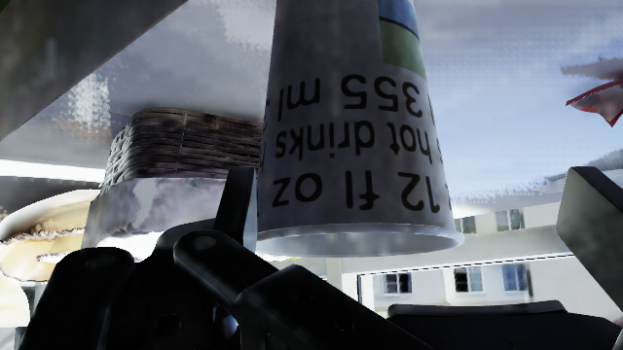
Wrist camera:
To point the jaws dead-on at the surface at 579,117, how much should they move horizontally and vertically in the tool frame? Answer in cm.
Right 18.5 centimetres; down 6.9 centimetres.
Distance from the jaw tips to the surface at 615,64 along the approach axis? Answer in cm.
17.8 centimetres.
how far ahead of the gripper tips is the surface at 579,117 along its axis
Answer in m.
0.251 metres.
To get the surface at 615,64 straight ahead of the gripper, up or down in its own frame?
Down.
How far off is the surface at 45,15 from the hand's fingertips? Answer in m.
0.344 metres.
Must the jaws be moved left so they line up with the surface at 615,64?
No.
